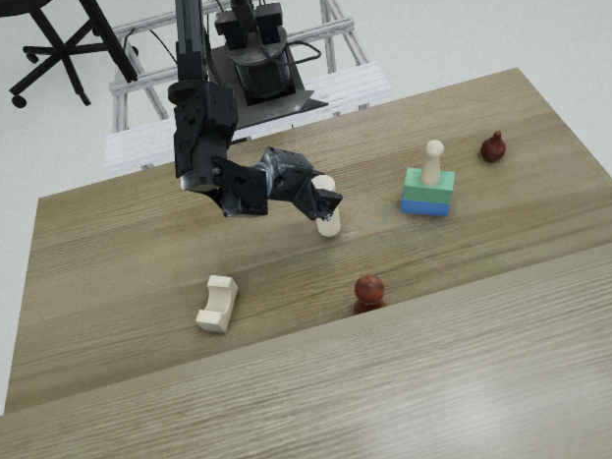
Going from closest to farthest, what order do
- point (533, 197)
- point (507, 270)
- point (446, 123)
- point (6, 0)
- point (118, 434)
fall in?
point (118, 434)
point (507, 270)
point (533, 197)
point (446, 123)
point (6, 0)

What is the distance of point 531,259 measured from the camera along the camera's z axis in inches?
19.99

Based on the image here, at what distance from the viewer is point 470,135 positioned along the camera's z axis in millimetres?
627

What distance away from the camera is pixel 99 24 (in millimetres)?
739

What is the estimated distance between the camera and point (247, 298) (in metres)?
0.534

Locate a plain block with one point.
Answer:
[220,318]

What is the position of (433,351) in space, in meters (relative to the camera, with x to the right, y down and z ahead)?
(0.101, 0.096, 0.336)

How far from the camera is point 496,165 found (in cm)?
59.0

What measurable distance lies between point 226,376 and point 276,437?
0.063m

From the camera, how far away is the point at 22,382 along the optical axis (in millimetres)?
514

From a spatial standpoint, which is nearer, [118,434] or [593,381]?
[593,381]

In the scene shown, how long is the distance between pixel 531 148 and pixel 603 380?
0.378 meters

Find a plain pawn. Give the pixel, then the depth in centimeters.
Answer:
(430, 169), 49.7 centimeters

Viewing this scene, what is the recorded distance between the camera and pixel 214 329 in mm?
507

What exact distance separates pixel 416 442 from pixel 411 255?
265 mm

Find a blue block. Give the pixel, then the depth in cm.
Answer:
[442, 209], 54.5 cm

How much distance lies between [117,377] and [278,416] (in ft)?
0.882

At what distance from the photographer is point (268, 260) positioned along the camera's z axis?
55.9cm

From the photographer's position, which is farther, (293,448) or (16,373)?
(16,373)

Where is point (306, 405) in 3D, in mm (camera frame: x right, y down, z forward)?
(0, 136, 328)

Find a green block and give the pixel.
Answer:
[414, 189]
